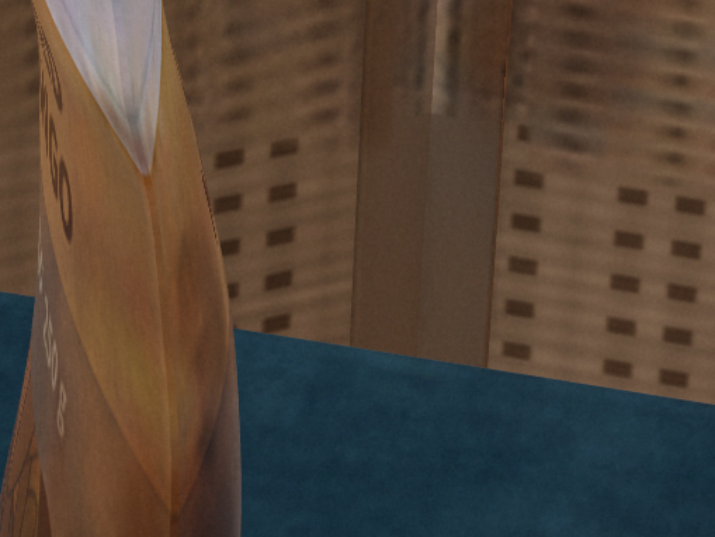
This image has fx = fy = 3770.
Query: closer one? pixel column 497, row 139 / pixel column 59, row 377
Result: The closer one is pixel column 59, row 377.
Query: the depth at pixel column 267, row 115 in feet?
Result: About 4.5 feet from the camera.
Query: How far back from the lens is pixel column 548, row 3 in feet?
Result: Depth: 4.5 feet.
Query: Which is the far one, pixel column 75, row 128 or pixel column 700, row 190?
Result: Farther: pixel column 700, row 190
Query: Estimate how far pixel column 267, row 115 lies from pixel column 75, row 128 in the physical scene. [feet]
Result: ~3.1 feet
Query: What's the depth to pixel column 201, row 34 in feet?
Result: The camera is 4.4 feet from pixel column 201, row 34.
